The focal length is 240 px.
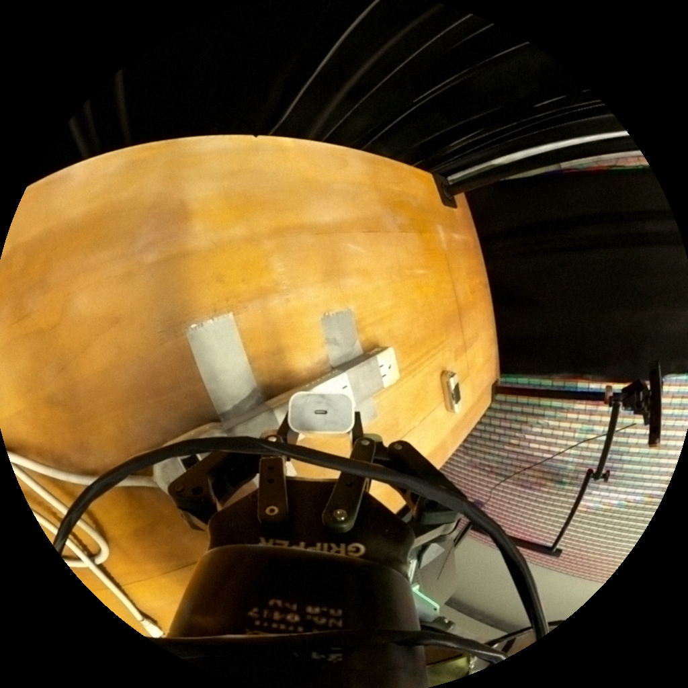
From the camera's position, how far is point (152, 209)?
0.15 metres

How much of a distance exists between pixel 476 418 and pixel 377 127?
66.8cm

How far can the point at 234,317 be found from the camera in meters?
0.21

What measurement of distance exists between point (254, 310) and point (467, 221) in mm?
573

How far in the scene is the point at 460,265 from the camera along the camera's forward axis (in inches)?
18.51

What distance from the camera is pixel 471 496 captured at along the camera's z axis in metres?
1.02

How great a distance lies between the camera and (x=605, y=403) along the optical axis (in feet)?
1.06

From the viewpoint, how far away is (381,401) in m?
0.32

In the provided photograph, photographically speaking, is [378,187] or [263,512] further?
[378,187]

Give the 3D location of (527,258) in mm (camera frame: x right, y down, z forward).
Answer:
(460, -215, 464)

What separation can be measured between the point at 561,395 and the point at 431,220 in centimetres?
52.6

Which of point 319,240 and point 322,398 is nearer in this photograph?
point 322,398

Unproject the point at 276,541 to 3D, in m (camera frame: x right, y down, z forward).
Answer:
(-0.025, 0.072, 0.066)

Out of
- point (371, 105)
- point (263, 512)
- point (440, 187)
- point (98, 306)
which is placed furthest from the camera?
point (440, 187)

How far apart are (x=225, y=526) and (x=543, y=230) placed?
75.5 cm

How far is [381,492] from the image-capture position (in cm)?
32.5

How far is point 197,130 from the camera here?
0.622 feet
